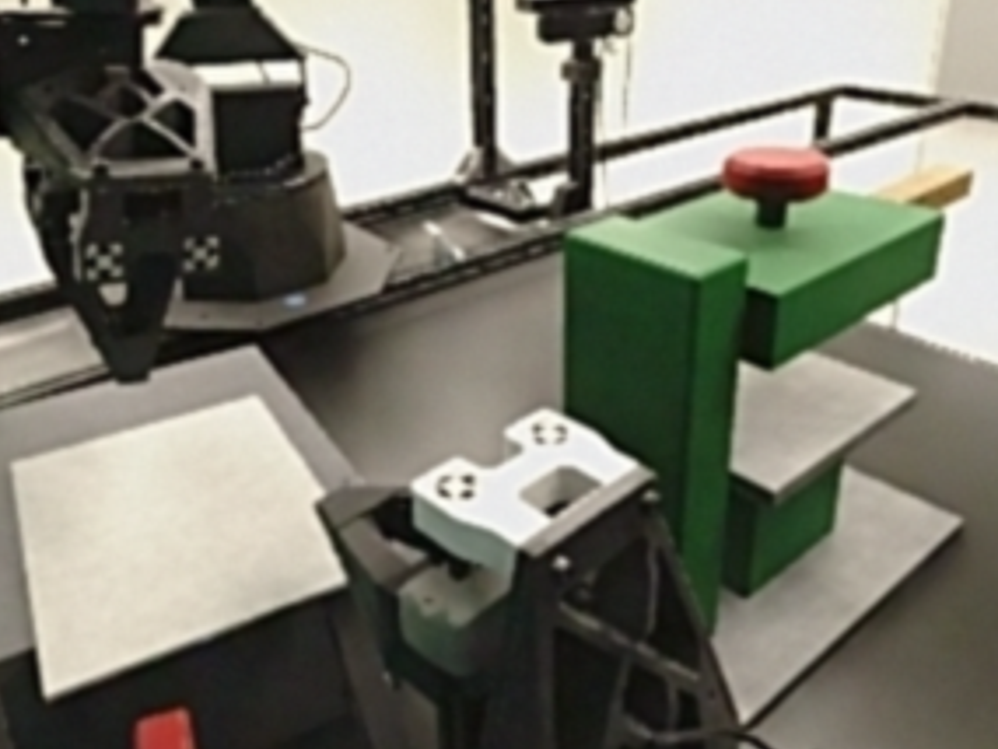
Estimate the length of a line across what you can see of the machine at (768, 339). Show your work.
Actual size ≈ 18.9 cm
Edge pixels: (690, 203), (908, 583)
Size in the image = √((908 − 690)² + (583 − 203)²) = 438 px
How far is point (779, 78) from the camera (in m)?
1.606
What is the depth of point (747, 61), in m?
1.537
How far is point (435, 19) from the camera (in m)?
1.132
